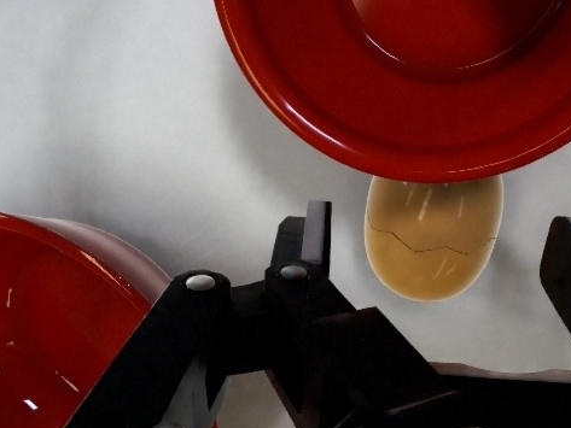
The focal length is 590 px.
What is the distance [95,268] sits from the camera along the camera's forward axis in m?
0.198

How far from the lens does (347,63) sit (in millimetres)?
171

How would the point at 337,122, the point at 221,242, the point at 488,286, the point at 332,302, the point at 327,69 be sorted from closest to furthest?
the point at 332,302
the point at 337,122
the point at 327,69
the point at 488,286
the point at 221,242

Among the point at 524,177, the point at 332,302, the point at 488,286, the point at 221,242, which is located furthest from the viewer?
the point at 221,242

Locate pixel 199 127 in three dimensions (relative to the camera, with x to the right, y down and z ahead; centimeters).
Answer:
(-3.3, -3.3, 23.1)

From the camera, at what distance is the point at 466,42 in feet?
0.611

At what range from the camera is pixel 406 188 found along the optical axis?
0.569 ft

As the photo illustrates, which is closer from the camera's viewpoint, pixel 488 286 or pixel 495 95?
pixel 495 95

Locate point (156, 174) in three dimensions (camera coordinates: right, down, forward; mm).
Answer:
(-52, -16, 245)

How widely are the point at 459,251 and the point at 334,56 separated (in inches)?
2.69

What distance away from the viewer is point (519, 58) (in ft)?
0.589

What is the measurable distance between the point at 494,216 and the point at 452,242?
1.6 centimetres

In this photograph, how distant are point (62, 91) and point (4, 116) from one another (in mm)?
32

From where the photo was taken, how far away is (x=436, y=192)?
16.9cm

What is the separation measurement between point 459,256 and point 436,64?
0.064 meters

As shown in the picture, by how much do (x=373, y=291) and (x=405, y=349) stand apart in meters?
0.147

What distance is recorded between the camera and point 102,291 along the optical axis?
0.895ft

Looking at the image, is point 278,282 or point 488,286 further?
point 488,286

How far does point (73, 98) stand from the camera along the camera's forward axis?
0.795ft

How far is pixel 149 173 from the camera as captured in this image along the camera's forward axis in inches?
9.69

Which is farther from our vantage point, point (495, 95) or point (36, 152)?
point (36, 152)

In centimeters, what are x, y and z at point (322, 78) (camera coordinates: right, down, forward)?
(1.0, -3.4, 15.0)

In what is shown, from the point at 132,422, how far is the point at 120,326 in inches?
7.99
